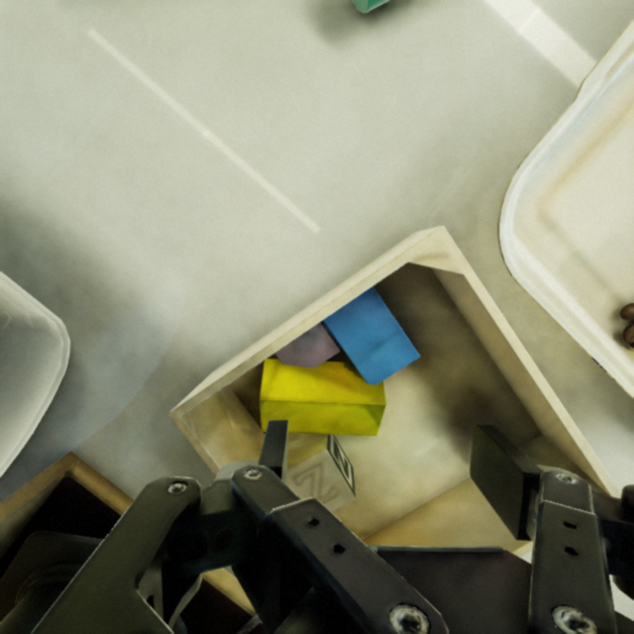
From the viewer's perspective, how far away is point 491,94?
20.4cm

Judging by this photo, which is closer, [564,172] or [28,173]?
[564,172]

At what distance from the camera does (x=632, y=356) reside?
21.1 centimetres

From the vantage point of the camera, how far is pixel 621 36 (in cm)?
12.9

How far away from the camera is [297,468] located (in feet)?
0.665

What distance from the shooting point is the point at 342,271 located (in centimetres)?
22.1

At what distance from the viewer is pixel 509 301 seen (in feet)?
0.717

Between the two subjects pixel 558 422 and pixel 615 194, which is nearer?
pixel 558 422

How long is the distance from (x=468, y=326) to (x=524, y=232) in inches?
2.08

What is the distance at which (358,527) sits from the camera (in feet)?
0.781

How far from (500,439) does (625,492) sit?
0.039 meters

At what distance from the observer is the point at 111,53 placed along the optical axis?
21.2 centimetres

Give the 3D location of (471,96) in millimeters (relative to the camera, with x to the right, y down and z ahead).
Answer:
(75, -107, 205)

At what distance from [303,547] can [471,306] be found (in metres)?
0.132

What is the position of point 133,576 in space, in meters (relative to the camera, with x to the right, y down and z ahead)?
(-0.033, 0.047, 0.076)

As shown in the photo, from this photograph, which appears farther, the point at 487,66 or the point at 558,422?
the point at 487,66

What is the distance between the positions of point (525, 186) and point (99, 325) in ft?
0.740

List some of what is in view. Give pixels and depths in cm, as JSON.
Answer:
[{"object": "yellow block", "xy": [356, 406], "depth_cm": 19.9}, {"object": "blue block", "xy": [373, 362], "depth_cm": 20.4}]
